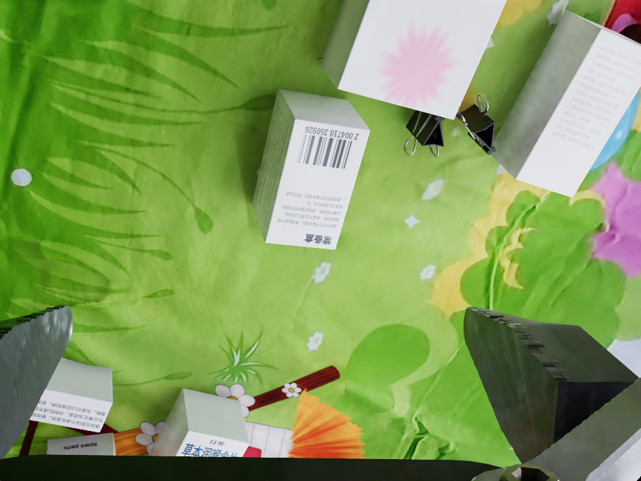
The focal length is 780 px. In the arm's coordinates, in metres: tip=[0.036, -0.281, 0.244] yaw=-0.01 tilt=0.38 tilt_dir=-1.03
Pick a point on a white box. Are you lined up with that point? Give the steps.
White box: at (552, 108)
Spot straight below the gripper: (182, 36)
Gap right in the picture ≈ 0.179 m
Gap up in the picture ≈ -0.037 m
Picture right, in the arm's axes = (cos(yaw), sin(yaw)) = (cos(-0.01), sin(-0.01)) = (1.000, -0.010)
Picture up, in the arm's axes = (-sin(yaw), cos(yaw)) = (0.010, 1.000)
Move = gap right × picture right + gap up × picture up = 0.179 × (1.000, -0.010) + (-0.037) × (0.010, 1.000) = (0.179, -0.039) m
Goal = tip + move = (0.036, -0.281) + (0.179, -0.039) = (0.215, -0.320) m
Length of the move = √(0.179² + (-0.039)²) = 0.183 m
Lined up (within 0.02 m)? 0.183 ≥ 0.02, so no
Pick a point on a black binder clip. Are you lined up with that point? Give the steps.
Black binder clip: at (422, 133)
Spot straight below the gripper: (182, 36)
Gap right in the picture ≈ 0.117 m
Gap up in the picture ≈ -0.051 m
Picture right, in the arm's axes = (cos(yaw), sin(yaw)) = (cos(-0.01), sin(-0.01)) = (1.000, -0.010)
Picture up, in the arm's axes = (-sin(yaw), cos(yaw)) = (0.010, 1.000)
Move = gap right × picture right + gap up × picture up = 0.117 × (1.000, -0.010) + (-0.051) × (0.010, 1.000) = (0.116, -0.052) m
Goal = tip + move = (0.036, -0.281) + (0.116, -0.052) = (0.152, -0.333) m
Length of the move = √(0.116² + (-0.052)²) = 0.127 m
Lined up (within 0.02 m)? 0.127 ≥ 0.02, so no
